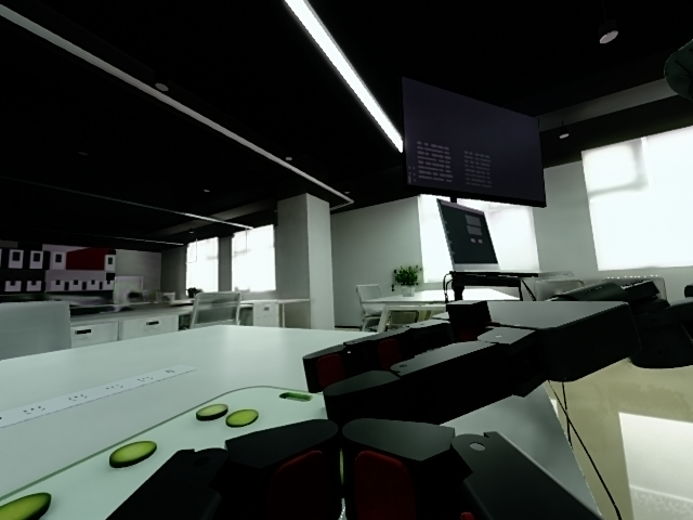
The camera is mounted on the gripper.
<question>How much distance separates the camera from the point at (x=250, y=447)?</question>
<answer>4.9 inches</answer>
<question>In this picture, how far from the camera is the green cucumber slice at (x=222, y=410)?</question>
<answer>11.8 inches</answer>
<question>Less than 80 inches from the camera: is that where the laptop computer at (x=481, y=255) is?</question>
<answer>Yes</answer>
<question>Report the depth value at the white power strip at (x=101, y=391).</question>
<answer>16.0 inches</answer>
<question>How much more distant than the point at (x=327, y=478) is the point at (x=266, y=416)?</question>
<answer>6.5 inches</answer>
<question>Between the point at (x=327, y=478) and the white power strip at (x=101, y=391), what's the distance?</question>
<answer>18.8 inches</answer>
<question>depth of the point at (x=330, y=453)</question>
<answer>5.0 inches</answer>
